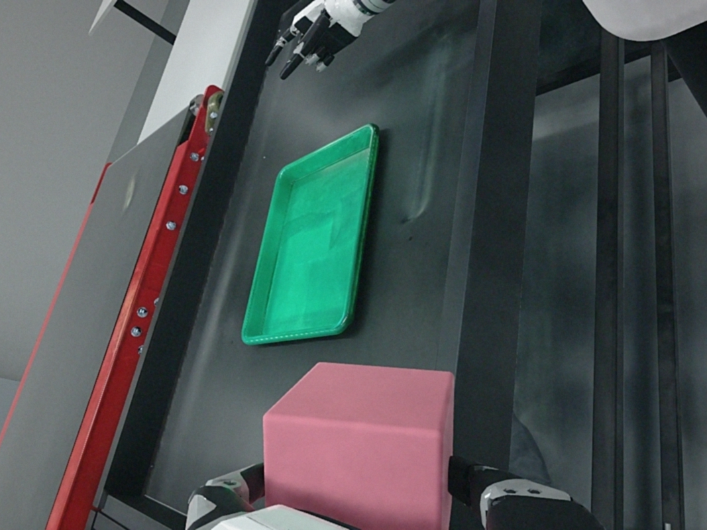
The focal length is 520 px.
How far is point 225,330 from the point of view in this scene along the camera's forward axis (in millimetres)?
966

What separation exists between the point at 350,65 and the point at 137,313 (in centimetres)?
65.6

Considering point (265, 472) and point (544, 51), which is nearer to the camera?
point (265, 472)

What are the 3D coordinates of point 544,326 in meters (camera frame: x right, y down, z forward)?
(0.460, 0.148, 1.240)

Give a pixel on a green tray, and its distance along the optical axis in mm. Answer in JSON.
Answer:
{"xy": [303, 254], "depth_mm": 860}

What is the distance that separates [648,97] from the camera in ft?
4.117

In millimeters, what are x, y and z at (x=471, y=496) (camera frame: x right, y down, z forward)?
(39, 76, 169)

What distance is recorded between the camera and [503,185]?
1.847 feet

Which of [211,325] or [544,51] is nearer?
[211,325]

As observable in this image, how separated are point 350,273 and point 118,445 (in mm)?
579

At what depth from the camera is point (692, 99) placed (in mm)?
1173

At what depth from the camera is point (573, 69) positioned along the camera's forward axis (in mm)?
1261

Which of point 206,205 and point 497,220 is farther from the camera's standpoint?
point 206,205

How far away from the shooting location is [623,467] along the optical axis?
0.676m

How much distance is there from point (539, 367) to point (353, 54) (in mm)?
810

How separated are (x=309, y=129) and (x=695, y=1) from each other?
785mm

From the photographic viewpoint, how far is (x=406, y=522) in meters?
0.161

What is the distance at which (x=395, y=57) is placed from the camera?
875mm
